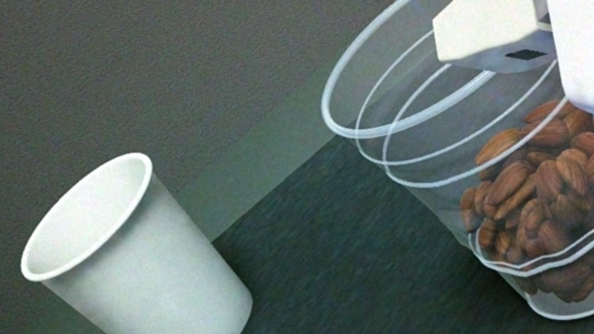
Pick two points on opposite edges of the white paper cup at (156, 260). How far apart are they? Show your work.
Actual size ≈ 6.9 cm
Opposite edges: (94, 324), (194, 223)
Size in the image = √((194 − 94)² + (324 − 223)²) = 142 px
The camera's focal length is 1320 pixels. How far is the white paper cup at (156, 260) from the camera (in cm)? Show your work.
Distance = focal length × actual size ÷ size in the image = 1320 × 6.9 ÷ 142 = 64.1 cm
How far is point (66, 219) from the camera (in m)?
0.677
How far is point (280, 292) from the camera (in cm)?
66.7
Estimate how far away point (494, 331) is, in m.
0.538
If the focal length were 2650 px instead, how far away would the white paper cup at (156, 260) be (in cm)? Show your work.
Distance = focal length × actual size ÷ size in the image = 2650 × 6.9 ÷ 142 = 128.8 cm
